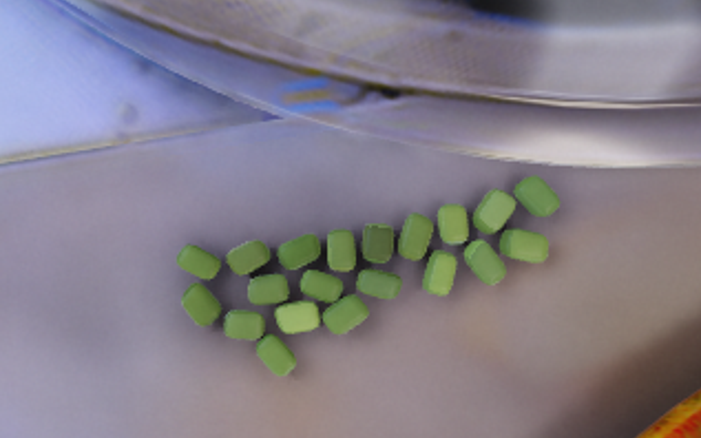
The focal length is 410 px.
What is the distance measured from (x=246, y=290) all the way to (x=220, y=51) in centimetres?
7.1

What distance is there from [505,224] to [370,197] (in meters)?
0.04

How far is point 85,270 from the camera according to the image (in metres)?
0.11

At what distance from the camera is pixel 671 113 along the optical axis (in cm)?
14.1

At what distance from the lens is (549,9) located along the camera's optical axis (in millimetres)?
111

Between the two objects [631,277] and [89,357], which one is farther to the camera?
[631,277]

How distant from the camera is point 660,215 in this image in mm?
142

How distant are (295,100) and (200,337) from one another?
0.07m

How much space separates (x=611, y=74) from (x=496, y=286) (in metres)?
0.06

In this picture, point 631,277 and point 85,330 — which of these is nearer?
point 85,330

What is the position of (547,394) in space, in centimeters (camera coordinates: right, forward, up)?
(5.4, 13.2, -5.0)

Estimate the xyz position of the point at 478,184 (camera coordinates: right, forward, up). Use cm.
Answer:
(3.5, 13.3, 1.0)

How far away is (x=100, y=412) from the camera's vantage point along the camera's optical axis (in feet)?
0.35

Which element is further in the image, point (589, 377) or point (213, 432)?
point (589, 377)

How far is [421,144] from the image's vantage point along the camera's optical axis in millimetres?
129

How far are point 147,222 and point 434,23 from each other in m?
0.10

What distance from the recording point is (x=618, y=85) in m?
0.13

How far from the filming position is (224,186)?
0.389 feet

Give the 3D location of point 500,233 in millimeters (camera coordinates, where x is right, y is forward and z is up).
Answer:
(41, 133, -4)

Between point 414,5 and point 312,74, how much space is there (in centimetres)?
3.2

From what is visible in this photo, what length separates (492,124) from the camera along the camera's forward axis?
5.19 inches
